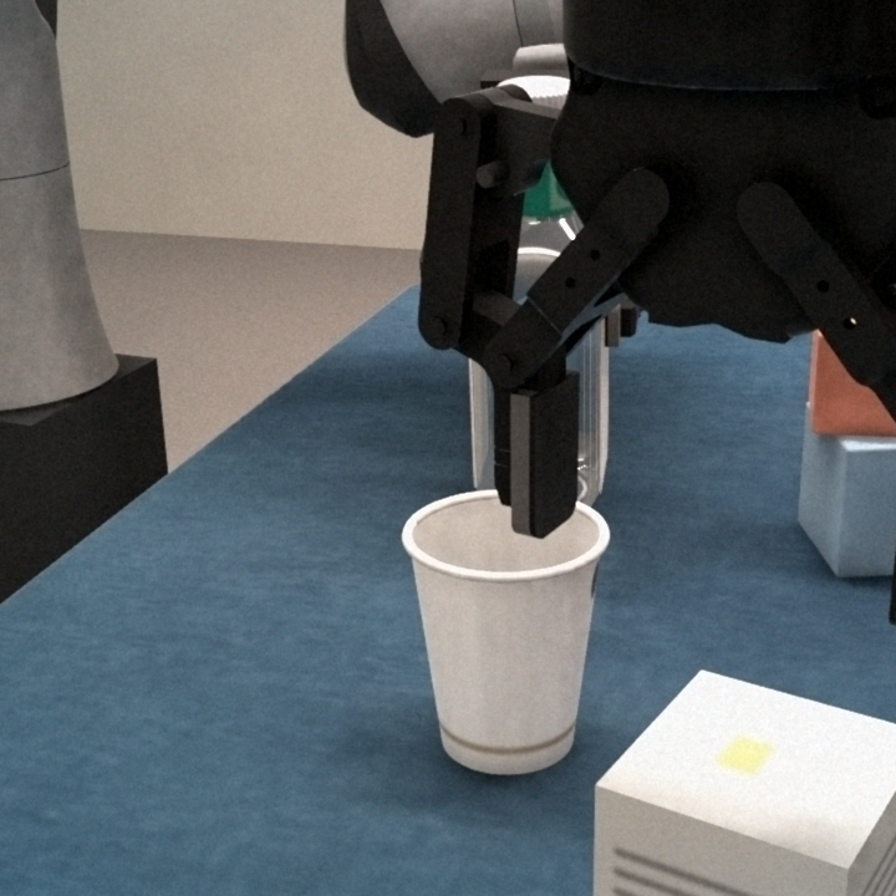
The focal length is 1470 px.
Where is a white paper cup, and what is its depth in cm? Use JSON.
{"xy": [510, 655], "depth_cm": 51.8}
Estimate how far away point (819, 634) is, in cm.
64.1
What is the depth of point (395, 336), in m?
1.054
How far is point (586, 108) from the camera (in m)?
0.307
